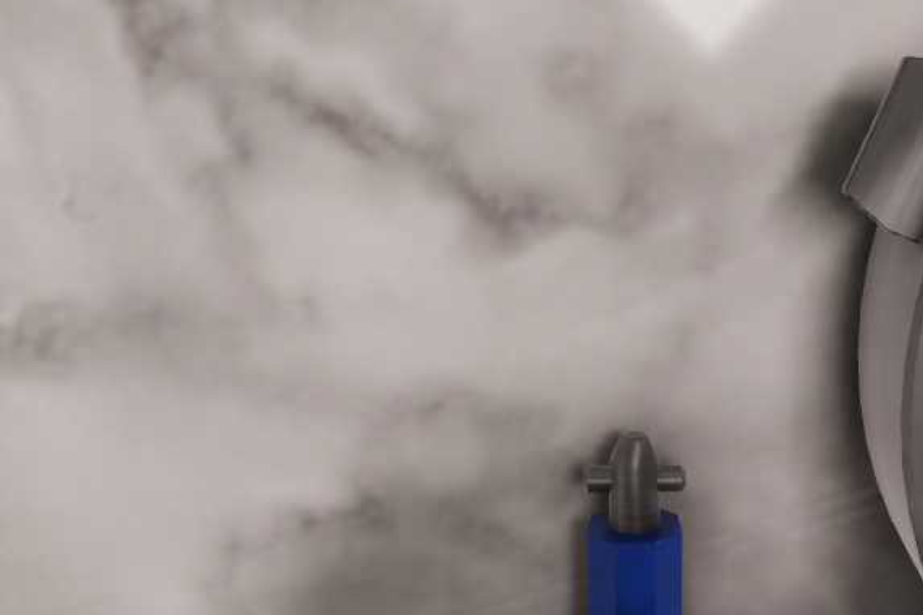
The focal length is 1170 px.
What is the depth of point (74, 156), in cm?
15.3
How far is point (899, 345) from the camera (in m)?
0.14
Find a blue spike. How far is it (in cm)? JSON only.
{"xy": [640, 530], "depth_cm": 16.0}
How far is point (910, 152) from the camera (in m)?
0.13
